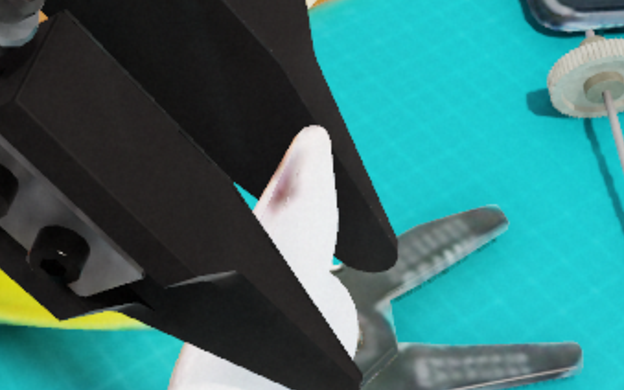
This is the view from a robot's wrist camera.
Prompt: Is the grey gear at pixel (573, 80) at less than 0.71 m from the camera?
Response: Yes

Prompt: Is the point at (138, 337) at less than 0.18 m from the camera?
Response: No

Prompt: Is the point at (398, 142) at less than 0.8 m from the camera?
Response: Yes

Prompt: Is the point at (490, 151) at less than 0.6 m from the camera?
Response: Yes

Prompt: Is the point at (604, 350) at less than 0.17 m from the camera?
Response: No

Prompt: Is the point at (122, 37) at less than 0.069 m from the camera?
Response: No

